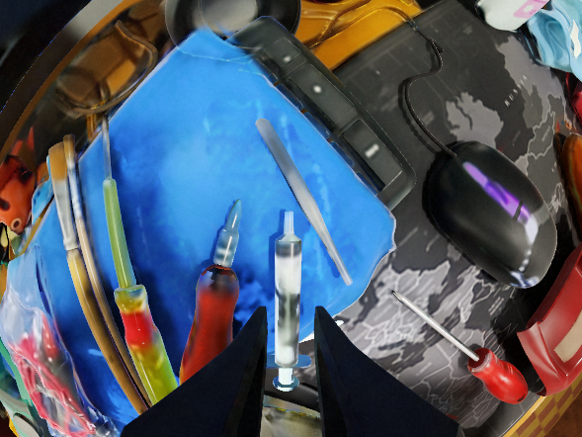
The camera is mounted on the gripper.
- Find the distance between the tweezers near 308,200 and the camera.
- 11.1cm
- Work out which of the red handled screwdriver near 501,371 and the thin brush near 74,191 is closer to the camera.
- the thin brush
- Estimate, in the real 3D scene, the distance from the thin brush near 74,191 to the red handled screwdriver near 501,371.
- 29.6cm
- How far would I have to move to get from the yellow handled screwdriver near 139,323 to the tweezers near 308,200 in a straight line?
- 10.0cm
